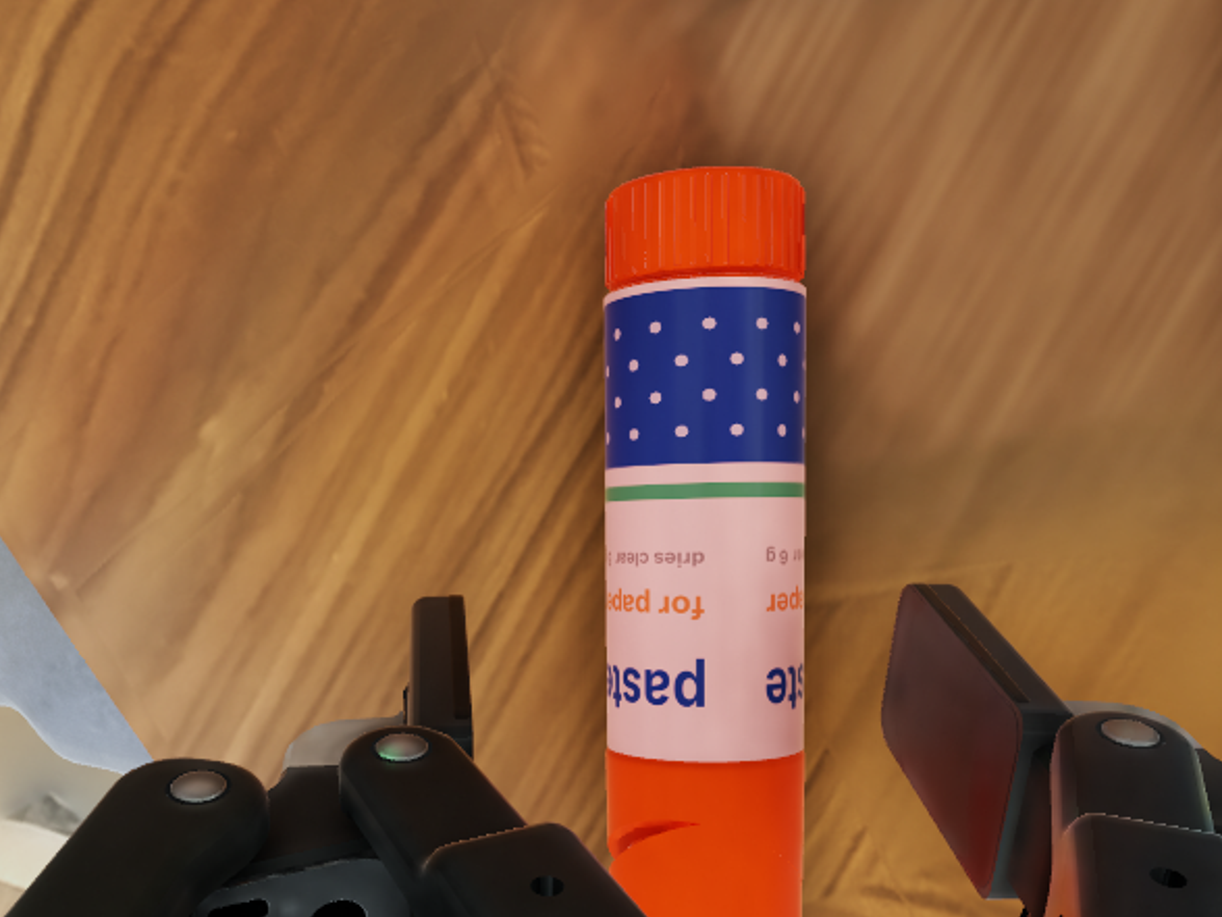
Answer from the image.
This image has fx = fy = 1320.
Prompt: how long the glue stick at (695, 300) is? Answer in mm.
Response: It measures roughly 85 millimetres.

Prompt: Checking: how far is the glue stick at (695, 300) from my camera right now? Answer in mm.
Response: I'd say 169 millimetres.

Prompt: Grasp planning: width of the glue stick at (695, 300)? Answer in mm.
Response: roughly 27 millimetres

